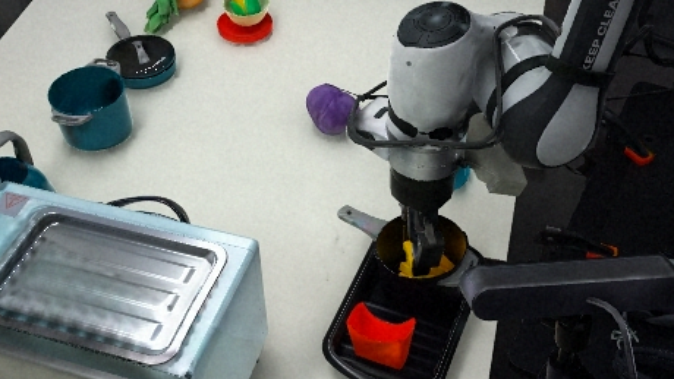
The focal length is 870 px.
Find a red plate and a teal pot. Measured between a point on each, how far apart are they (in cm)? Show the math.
Red plate: pixel (233, 32), depth ≈ 151.0 cm
Teal pot: pixel (78, 110), depth ≈ 137.5 cm
Difference in the image plane ≈ 27.5 cm
Depth difference = 151.0 - 137.5 = 13.5 cm
Distance = √(difference in the image plane² + depth difference²) = √(27.5² + 13.5²) = 30.6 cm
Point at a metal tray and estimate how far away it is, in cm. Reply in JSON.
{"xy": [144, 299], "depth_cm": 88.7}
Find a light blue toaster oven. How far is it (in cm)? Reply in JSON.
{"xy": [239, 324], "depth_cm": 93.7}
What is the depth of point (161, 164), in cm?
130.5
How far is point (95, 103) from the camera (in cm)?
138.2
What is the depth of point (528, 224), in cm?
225.0
